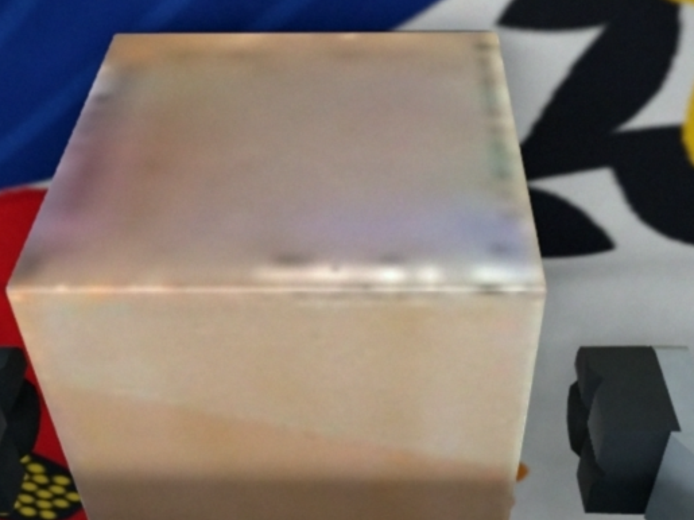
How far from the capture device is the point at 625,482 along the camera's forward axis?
0.12 m

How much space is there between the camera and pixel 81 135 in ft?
0.41

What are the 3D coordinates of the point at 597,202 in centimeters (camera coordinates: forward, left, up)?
(16.8, -4.5, 1.0)

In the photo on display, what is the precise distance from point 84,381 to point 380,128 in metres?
0.05

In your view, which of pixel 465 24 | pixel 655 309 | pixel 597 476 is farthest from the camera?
pixel 655 309

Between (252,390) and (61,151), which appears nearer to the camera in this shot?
(252,390)

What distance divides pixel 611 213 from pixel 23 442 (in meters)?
0.10

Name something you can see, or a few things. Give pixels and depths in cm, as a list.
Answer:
- wooden cube (197, 291): 10.3 cm

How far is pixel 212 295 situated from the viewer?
0.10m

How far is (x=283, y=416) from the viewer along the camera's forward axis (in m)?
0.12

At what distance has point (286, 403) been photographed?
0.377 feet

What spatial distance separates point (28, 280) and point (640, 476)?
0.263 feet

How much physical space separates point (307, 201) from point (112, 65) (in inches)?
1.74

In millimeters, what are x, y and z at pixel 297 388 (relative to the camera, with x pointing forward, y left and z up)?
(113, 6, -15)

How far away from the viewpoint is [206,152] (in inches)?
4.79

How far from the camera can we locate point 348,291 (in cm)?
10.2

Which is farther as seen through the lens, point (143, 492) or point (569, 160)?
point (569, 160)

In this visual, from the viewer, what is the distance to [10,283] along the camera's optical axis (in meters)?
0.10
